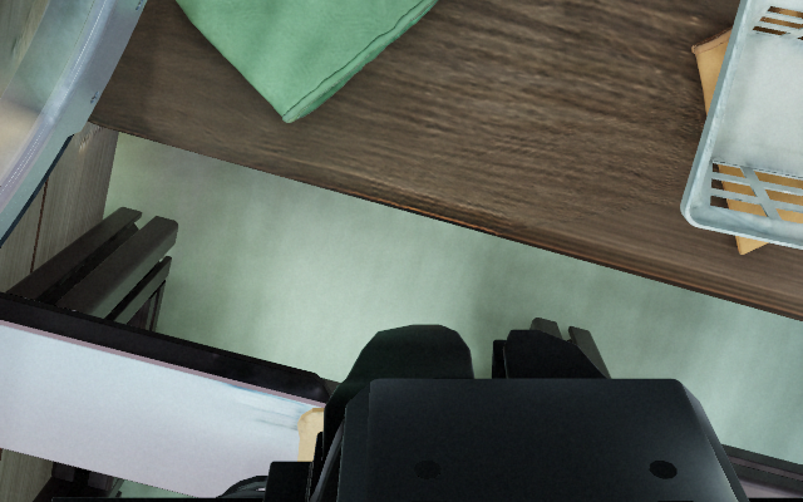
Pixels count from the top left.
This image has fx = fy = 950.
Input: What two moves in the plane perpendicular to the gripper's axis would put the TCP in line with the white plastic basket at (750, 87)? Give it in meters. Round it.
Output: right: 0.15; down: 0.04
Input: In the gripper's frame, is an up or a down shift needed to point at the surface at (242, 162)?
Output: down
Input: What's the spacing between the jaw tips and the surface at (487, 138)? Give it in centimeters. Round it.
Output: 32
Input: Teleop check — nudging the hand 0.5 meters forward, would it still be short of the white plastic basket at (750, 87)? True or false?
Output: false
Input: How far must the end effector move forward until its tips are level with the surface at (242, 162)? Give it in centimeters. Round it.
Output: 31
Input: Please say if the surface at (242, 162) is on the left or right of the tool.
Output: left
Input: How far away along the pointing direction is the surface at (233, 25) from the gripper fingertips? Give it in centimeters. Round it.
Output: 31
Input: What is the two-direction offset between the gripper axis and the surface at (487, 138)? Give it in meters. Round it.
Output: right: 0.03; down: 0.07
